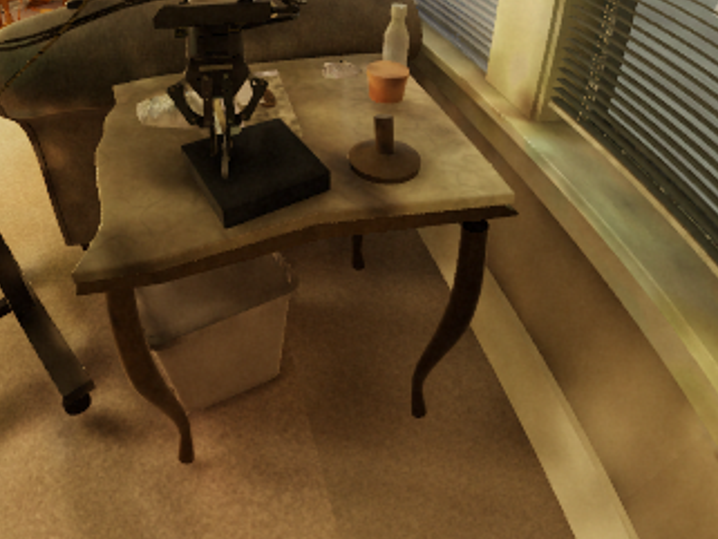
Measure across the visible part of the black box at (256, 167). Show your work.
Real span ≈ 15.5 cm
Edge pixels: (199, 189), (308, 148)
Apparent span = √((308 − 199)² + (189 − 148)²) = 116 px
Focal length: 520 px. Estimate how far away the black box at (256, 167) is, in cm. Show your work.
Depth = focal length × real span ÷ apparent span = 520 × 15.5 ÷ 116 = 69.5 cm
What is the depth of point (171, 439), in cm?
100.1
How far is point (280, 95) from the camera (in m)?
0.84
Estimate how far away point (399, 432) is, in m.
1.00
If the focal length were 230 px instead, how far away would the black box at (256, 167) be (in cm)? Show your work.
Depth = focal length × real span ÷ apparent span = 230 × 15.5 ÷ 116 = 30.7 cm
